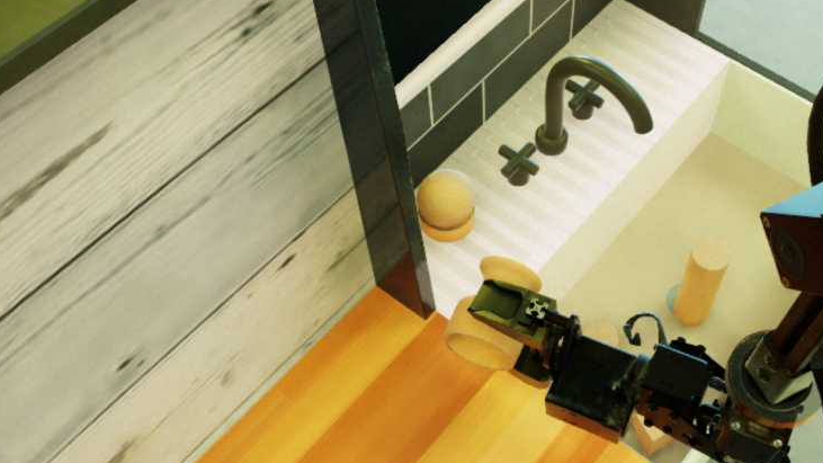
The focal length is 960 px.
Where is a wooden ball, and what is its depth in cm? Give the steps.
Position in the image: (444, 197)
Edge pixels: (425, 218), (466, 177)
Size in the image = √((466 - 425)² + (218 - 177)²) = 58 px
Physical size ≈ 4.1 cm
Depth = focal length × physical size / size in the image = 960 × 4.1 / 58 = 67.9 cm
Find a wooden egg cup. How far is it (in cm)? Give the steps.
Position in the image: (479, 349)
Edge pixels: (453, 312), (508, 370)
Size in the image = √((508 - 453)² + (370 - 312)²) = 80 px
Physical size ≈ 4.9 cm
Depth = focal length × physical size / size in the image = 960 × 4.9 / 80 = 58.8 cm
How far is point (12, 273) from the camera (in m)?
0.394
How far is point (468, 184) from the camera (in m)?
0.683
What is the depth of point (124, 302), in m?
0.463
